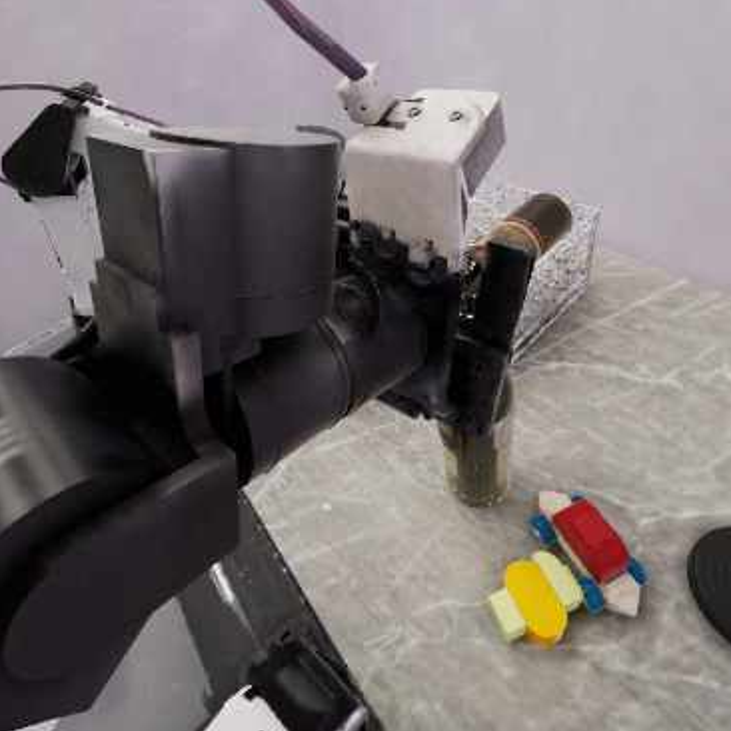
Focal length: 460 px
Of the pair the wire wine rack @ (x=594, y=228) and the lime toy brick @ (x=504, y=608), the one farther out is the wire wine rack.
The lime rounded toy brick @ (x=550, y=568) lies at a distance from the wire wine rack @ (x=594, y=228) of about 450 millimetres.
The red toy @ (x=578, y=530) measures 45 millimetres across.
